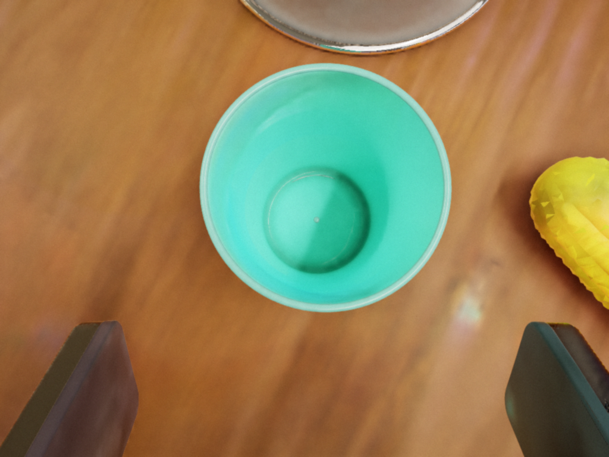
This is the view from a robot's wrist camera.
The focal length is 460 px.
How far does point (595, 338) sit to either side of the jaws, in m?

Right by 0.095 meters.

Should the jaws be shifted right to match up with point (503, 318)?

Yes.

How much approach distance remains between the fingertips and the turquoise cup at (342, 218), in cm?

7.1 centimeters.

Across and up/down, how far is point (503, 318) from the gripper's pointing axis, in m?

Right by 0.064 meters, down by 0.043 meters.

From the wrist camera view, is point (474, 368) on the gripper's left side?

No.

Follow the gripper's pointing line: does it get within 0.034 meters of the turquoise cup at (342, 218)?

Yes.

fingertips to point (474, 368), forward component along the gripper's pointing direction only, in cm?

4.4 centimeters.

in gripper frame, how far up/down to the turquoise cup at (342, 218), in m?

Down by 0.014 meters.

